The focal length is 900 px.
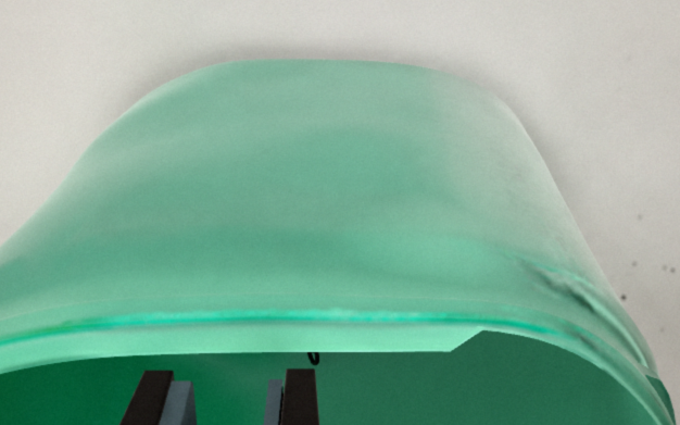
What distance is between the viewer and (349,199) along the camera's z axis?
21.4cm

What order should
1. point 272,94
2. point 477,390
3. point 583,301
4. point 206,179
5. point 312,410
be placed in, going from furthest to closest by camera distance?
point 477,390, point 272,94, point 206,179, point 583,301, point 312,410

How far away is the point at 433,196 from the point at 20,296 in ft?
0.315

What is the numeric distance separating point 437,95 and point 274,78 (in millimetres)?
56

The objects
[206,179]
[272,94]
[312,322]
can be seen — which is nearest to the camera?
[312,322]

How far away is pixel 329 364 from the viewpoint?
1.175 feet

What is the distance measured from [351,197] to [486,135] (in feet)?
0.238

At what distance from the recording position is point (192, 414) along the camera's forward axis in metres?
0.129

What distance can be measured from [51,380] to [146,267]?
123 mm

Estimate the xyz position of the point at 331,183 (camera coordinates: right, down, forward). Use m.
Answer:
(-0.002, -0.007, 0.224)

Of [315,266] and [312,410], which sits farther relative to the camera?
[315,266]

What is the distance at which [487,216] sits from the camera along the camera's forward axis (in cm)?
21.1

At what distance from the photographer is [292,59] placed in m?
0.332

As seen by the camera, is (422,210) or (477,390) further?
(477,390)

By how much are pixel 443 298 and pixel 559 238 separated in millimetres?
53

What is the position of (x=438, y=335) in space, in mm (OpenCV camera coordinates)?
(19, 23, 171)

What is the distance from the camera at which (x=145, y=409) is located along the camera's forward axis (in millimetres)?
122

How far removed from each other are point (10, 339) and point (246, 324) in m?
0.045

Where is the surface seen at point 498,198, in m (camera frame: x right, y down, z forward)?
(0.039, -0.004, 0.226)

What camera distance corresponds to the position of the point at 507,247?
0.197 metres

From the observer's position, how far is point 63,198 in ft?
0.777

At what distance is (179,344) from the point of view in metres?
0.171
